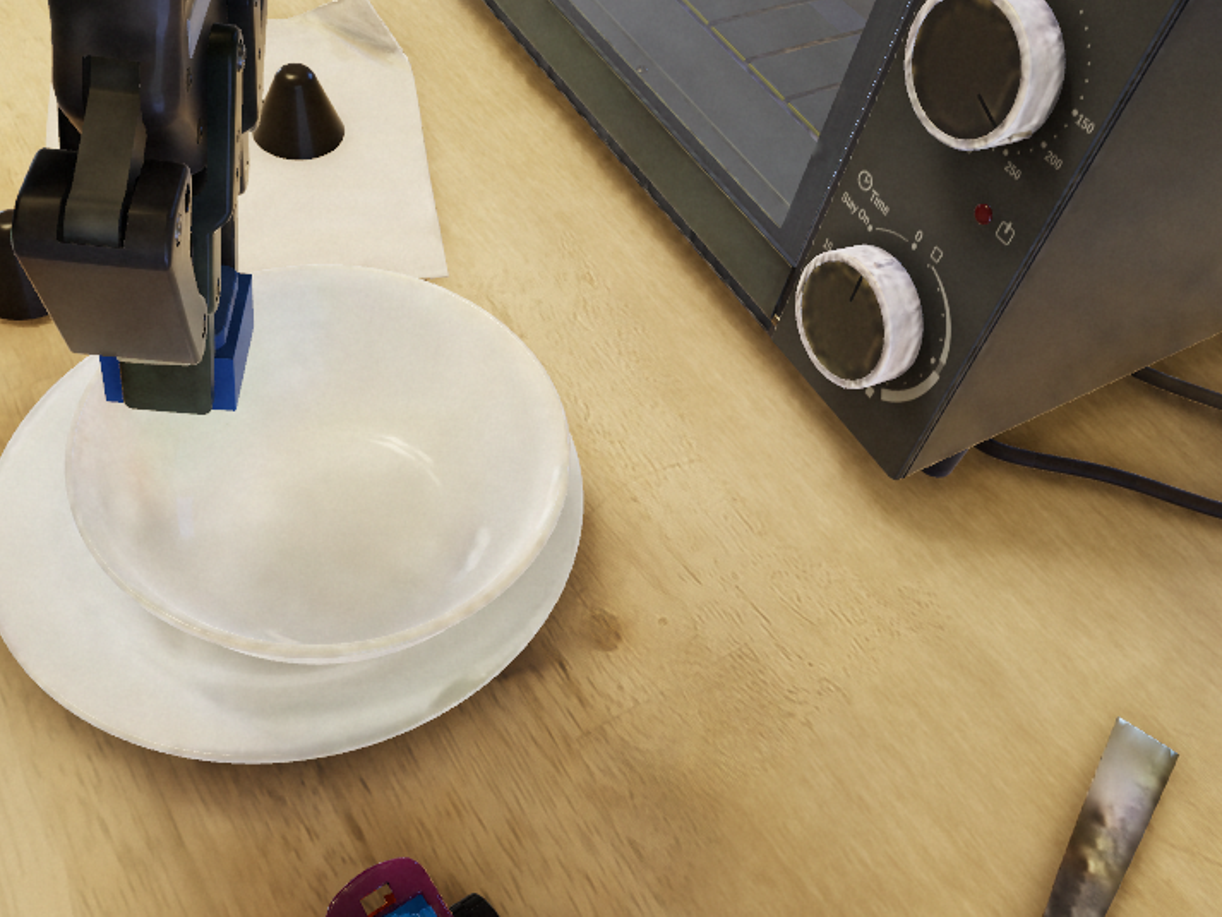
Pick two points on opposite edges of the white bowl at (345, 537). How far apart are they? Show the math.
Physical size: about 13.6 cm
Edges: (123, 591), (523, 342)
Size in pixels = sqrt((523 - 123)^2 + (591 - 342)^2) = 471 px
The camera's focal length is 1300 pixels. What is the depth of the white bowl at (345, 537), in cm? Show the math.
Distance = focal length * physical size / size in pixels = 1300 * 13.6 / 471 = 37.5 cm
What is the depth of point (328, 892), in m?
0.328
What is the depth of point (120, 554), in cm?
33.9
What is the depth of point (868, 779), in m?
0.367
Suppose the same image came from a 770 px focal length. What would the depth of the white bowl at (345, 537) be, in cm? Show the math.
Distance = focal length * physical size / size in pixels = 770 * 13.6 / 471 = 22.2 cm
